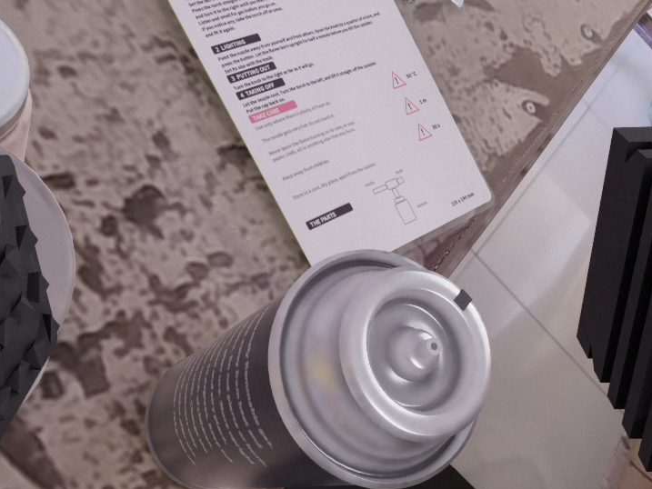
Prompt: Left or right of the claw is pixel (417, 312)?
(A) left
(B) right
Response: (B) right

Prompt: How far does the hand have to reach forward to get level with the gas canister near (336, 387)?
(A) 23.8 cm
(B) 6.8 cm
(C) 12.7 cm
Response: (B) 6.8 cm

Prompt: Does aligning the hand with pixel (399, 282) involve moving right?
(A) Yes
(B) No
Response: (A) Yes

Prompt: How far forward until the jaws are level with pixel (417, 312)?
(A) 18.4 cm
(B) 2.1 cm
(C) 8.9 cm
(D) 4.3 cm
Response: (C) 8.9 cm

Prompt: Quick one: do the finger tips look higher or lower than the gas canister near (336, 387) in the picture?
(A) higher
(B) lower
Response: (A) higher

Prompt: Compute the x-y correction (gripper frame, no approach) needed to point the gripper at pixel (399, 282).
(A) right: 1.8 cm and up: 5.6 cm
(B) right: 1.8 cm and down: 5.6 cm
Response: (B) right: 1.8 cm and down: 5.6 cm

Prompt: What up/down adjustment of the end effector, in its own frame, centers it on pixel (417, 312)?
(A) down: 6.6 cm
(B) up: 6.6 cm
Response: (A) down: 6.6 cm

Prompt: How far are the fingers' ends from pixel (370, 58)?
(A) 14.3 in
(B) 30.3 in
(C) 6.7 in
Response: (A) 14.3 in

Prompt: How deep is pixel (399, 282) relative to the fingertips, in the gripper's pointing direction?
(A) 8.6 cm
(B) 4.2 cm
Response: (A) 8.6 cm

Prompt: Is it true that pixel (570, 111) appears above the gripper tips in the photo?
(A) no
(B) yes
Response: (B) yes

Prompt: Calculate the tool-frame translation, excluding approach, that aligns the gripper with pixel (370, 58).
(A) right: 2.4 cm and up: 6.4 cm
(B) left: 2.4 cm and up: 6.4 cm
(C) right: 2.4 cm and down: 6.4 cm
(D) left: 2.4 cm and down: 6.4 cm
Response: (C) right: 2.4 cm and down: 6.4 cm

